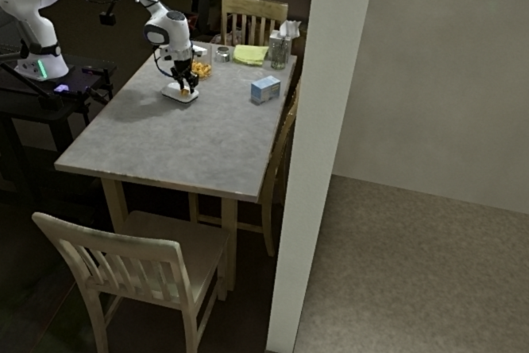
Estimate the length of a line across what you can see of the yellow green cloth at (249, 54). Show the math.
True size ≈ 16.6 cm
Opposite edges: (233, 53), (264, 56)
Size in pixels = sqrt((264 - 233)^2 + (56 - 53)^2) = 31 px
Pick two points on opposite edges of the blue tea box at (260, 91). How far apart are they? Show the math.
True size ≈ 14.9 cm
Opposite edges: (250, 95), (280, 84)
Size in pixels = sqrt((280 - 250)^2 + (95 - 84)^2) = 32 px
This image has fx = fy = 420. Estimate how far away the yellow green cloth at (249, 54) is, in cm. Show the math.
Depth = focal length * true size / size in pixels = 420 * 16.6 / 31 = 224.9 cm
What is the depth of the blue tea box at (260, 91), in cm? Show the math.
Depth = focal length * true size / size in pixels = 420 * 14.9 / 32 = 195.6 cm
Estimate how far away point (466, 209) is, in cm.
269.2
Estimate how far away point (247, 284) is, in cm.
212.4
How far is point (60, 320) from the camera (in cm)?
189.2
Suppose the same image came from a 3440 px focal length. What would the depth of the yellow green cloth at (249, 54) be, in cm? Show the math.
Depth = focal length * true size / size in pixels = 3440 * 16.6 / 31 = 1842.1 cm
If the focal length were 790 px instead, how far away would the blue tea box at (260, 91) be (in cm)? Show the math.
Depth = focal length * true size / size in pixels = 790 * 14.9 / 32 = 367.8 cm
